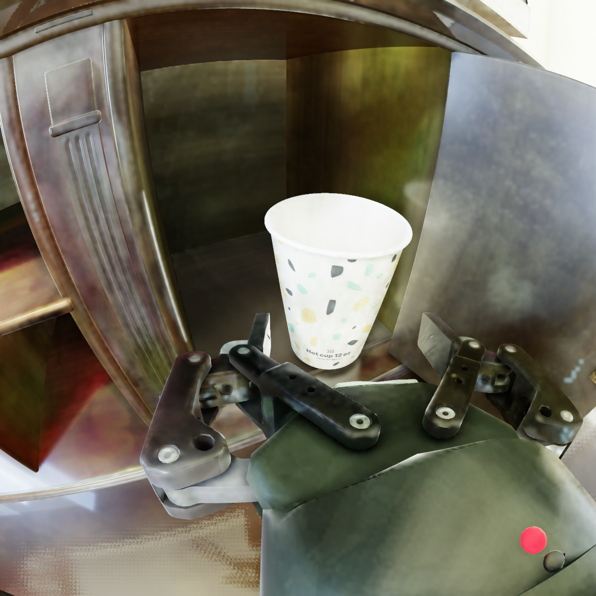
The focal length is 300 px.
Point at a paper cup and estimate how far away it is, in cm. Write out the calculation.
Position in the image: (315, 240)
Endpoints: (330, 193), (364, 344)
Apparent size = √((364 − 330)² + (344 − 193)²) = 155 px
Physical size ≈ 11.2 cm
Distance from the camera = focal length × physical size ÷ apparent size = 300 × 11.2 ÷ 155 = 21.7 cm
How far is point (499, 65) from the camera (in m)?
0.087
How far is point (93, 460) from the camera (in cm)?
15.7
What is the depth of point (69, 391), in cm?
19.9
